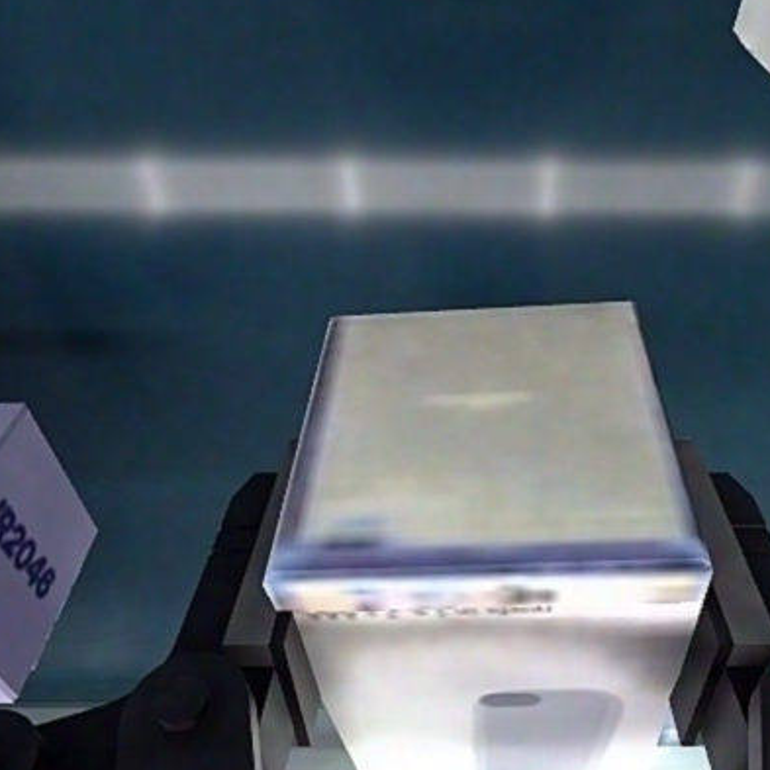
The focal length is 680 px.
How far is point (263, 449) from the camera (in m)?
0.238
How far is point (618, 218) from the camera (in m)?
0.178
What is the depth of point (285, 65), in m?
0.152
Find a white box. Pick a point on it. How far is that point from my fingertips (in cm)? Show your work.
Where the fingertips would meet: pixel (490, 500), depth: about 10.6 cm
White box: pixel (557, 508), depth: about 7.6 cm
Ahead = object depth - fingertip depth = 7.6 - 10.6 = -3.0 cm
Right of the fingertips: about 0.6 cm
Down from the fingertips: about -0.3 cm
Distance = sqrt(ahead^2 + right^2 + down^2) = sqrt((-3.0)^2 + 0.6^2 + (-0.3)^2) = 3.1 cm
